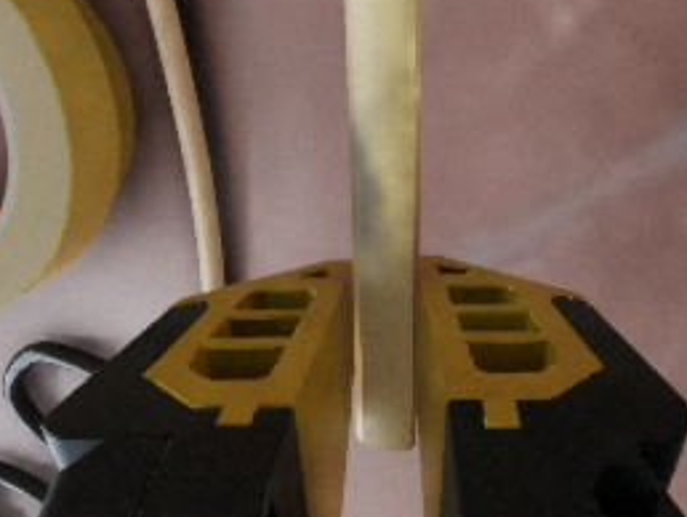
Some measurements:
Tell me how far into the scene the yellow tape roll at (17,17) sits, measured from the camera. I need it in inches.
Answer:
5.7
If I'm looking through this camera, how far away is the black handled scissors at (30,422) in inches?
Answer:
9.5
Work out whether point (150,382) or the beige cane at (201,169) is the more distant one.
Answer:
beige cane at (201,169)
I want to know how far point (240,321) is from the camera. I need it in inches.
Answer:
3.9
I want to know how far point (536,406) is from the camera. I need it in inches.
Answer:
2.7
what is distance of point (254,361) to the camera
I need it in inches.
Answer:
3.5
